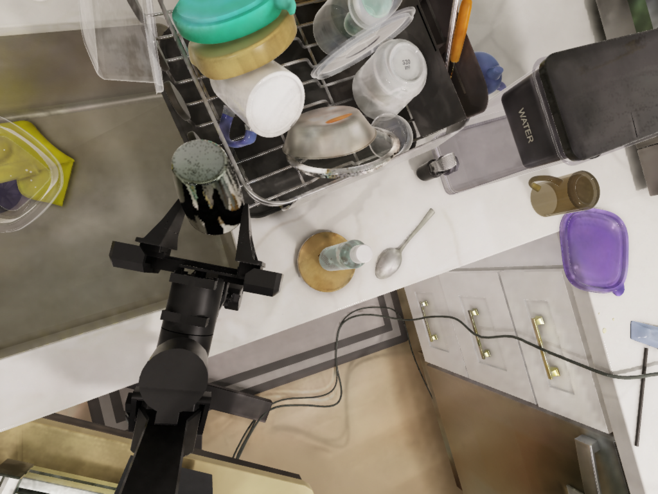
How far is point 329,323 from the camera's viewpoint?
155.7 centimetres

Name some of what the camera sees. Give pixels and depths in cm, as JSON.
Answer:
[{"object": "white mug", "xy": [274, 89], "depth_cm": 43.2}, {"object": "water dispenser", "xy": [610, 107], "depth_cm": 44.8}, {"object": "drawer", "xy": [441, 340], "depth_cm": 137.7}, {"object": "clear lid", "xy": [364, 49], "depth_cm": 52.9}, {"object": "orange handled utensil", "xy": [458, 43], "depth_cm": 50.6}, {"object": "purple lid", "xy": [603, 251], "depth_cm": 77.6}]

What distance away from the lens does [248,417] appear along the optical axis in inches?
52.49

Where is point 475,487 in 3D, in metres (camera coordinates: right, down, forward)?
(0.561, 0.917, 1.447)

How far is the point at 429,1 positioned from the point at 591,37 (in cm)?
52.1

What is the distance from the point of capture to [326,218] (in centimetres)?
60.3

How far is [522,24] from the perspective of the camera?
29.94 inches

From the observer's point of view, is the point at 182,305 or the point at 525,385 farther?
the point at 525,385

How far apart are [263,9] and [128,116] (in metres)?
0.459

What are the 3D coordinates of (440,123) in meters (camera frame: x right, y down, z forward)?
(0.161, -0.177, 0.546)

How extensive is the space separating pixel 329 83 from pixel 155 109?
0.402m

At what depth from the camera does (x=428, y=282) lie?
134.1cm

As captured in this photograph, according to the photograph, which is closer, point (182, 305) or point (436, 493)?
point (182, 305)

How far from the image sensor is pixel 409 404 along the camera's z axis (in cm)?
164.8

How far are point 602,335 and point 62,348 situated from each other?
3.072 ft

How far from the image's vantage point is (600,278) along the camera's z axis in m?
0.768

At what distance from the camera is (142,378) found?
0.326m

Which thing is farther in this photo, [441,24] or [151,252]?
[441,24]
